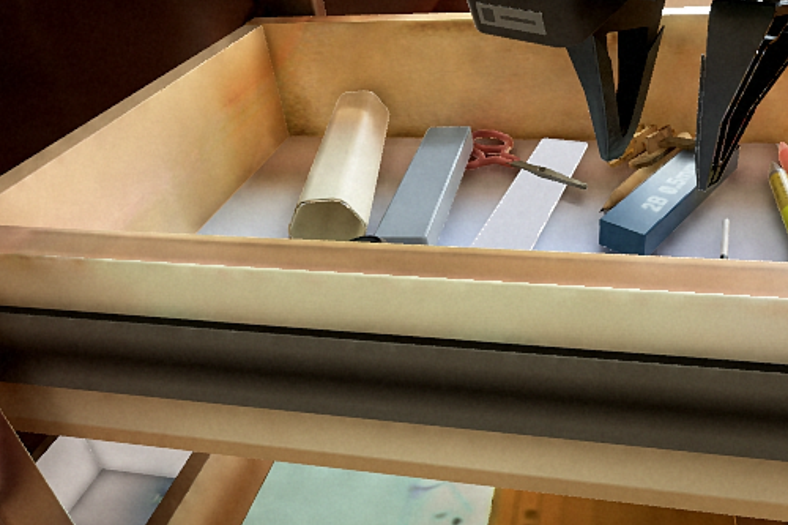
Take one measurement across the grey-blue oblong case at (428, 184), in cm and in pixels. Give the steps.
Actual span: about 2.9 cm
Edge pixels: (405, 173), (453, 197)
Apparent span = sqrt((453 - 405)^2 + (197 - 173)^2) = 54 px
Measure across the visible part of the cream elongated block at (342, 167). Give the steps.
Actual span: about 3.3 cm
Edge pixels: (313, 161), (377, 174)
Apparent span = sqrt((377 - 313)^2 + (174 - 161)^2) = 65 px
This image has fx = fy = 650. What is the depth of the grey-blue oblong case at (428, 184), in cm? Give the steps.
Distance = focal length * actual span / apparent span = 650 * 2.9 / 54 = 34.9 cm
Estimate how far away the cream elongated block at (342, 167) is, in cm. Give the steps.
Distance = focal length * actual span / apparent span = 650 * 3.3 / 65 = 33.0 cm
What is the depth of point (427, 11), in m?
0.942
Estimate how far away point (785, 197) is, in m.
0.304
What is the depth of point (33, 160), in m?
0.251
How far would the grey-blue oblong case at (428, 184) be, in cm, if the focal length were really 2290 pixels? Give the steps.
Distance = focal length * actual span / apparent span = 2290 * 2.9 / 54 = 123.0 cm
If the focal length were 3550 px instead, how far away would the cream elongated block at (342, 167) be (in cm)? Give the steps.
Distance = focal length * actual span / apparent span = 3550 * 3.3 / 65 = 180.2 cm
